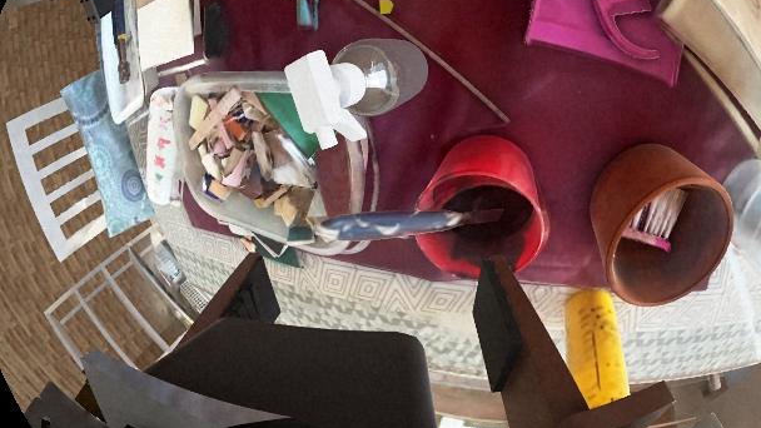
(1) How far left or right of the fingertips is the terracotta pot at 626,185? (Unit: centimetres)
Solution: right 18.3 cm
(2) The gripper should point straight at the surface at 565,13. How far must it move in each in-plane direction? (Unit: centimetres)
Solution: right 14.3 cm, then up 12.8 cm
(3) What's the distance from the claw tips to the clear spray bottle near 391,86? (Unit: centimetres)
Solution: roughly 13.4 cm
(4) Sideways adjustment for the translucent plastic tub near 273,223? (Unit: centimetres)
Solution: left 14.8 cm
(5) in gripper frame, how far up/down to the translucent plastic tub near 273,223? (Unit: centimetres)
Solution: down 10.5 cm
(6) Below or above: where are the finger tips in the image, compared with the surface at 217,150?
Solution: below
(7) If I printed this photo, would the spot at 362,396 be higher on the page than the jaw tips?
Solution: no
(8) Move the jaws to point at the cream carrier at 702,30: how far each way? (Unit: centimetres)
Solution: right 24.0 cm, then up 13.5 cm
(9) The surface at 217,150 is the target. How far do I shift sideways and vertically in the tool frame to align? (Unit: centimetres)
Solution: left 22.9 cm, then down 1.6 cm
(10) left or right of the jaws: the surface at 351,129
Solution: left
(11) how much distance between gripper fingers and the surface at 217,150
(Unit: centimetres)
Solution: roughly 34.4 cm
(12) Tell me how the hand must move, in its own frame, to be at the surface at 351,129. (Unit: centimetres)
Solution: left 1.9 cm, then up 3.6 cm, then forward 9.2 cm
